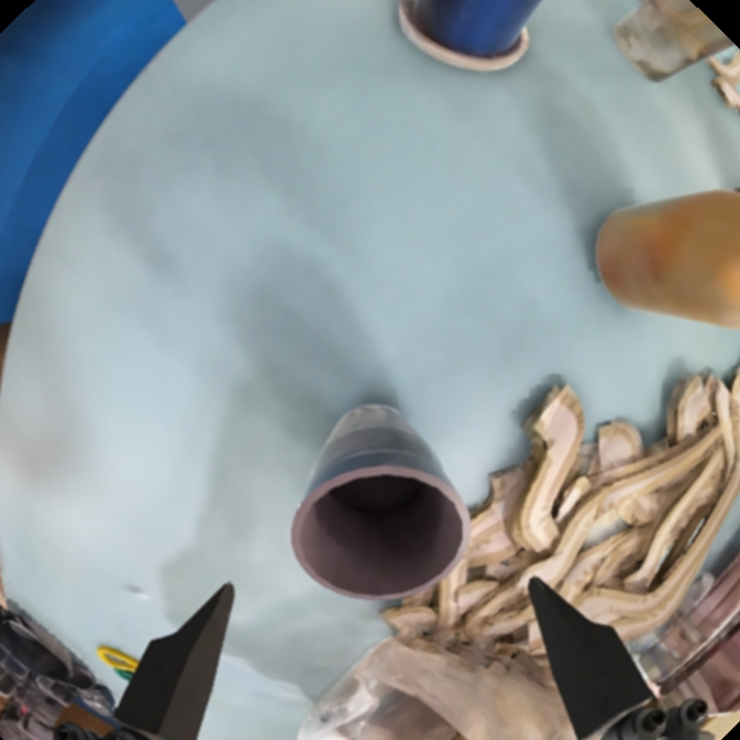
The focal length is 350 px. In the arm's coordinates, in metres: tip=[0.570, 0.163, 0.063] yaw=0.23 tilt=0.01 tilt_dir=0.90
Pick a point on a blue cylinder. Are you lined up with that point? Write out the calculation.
Blue cylinder: at (454, 15)
Where the gripper would land: (374, 468)
Gap right in the picture ≈ 0.044 m
Gap up in the picture ≈ 0.253 m
Picture right, in the arm's axes = (cos(yaw), sin(yaw)) = (cos(0.23), sin(0.23)) = (0.974, 0.228)
Picture up, in the arm's axes = (-sin(yaw), cos(yaw)) = (-0.228, 0.974)
Move = gap right × picture right + gap up × picture up = 0.044 × (0.974, 0.228) + 0.253 × (-0.228, 0.974) = (-0.015, 0.256) m
Target = tip + move = (0.570, 0.163) + (-0.015, 0.256) = (0.555, 0.419) m
Distance to move = √((-0.015)² + 0.256²) = 0.256 m
Lined up (within 0.02 m)? 0.256 ≥ 0.02, so no
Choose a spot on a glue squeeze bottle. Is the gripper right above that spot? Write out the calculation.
Glue squeeze bottle: at (727, 237)
Where the gripper would land: (374, 468)
Gap right in the picture ≈ 0.143 m
Gap up in the picture ≈ 0.126 m
Picture right, in the arm's axes = (cos(yaw), sin(yaw)) = (cos(0.23), sin(0.23)) = (0.974, 0.228)
Picture up, in the arm's axes = (-sin(yaw), cos(yaw)) = (-0.228, 0.974)
Move = gap right × picture right + gap up × picture up = 0.143 × (0.974, 0.228) + 0.126 × (-0.228, 0.974) = (0.111, 0.155) m
Target = tip + move = (0.570, 0.163) + (0.111, 0.155) = (0.681, 0.318) m
Distance to move = √(0.111² + 0.155²) = 0.191 m
Lined up (within 0.02 m)? 0.191 ≥ 0.02, so no
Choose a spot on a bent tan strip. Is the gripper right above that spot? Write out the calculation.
Bent tan strip: at (614, 590)
Where the gripper would land: (374, 468)
Gap right in the picture ≈ 0.206 m
Gap up in the picture ≈ -0.133 m
Picture right, in the arm's axes = (cos(yaw), sin(yaw)) = (cos(0.23), sin(0.23)) = (0.974, 0.228)
Picture up, in the arm's axes = (-sin(yaw), cos(yaw)) = (-0.228, 0.974)
Move = gap right × picture right + gap up × picture up = 0.206 × (0.974, 0.228) + (-0.133) × (-0.228, 0.974) = (0.231, -0.083) m
Target = tip + move = (0.570, 0.163) + (0.231, -0.083) = (0.801, 0.080) m
Distance to move = √(0.231² + (-0.083)²) = 0.245 m
Lined up (within 0.02 m)? 0.245 ≥ 0.02, so no
